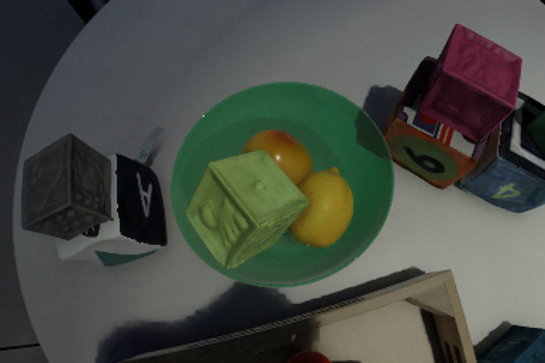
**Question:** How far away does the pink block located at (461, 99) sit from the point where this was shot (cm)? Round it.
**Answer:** 18 cm

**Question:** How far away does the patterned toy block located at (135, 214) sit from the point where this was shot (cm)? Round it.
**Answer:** 23 cm

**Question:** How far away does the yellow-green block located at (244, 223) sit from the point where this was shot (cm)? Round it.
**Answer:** 19 cm

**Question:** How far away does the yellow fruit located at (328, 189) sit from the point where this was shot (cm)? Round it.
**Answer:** 23 cm

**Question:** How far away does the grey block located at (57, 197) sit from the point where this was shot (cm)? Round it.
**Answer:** 16 cm

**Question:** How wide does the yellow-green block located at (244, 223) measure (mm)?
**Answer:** 74 mm

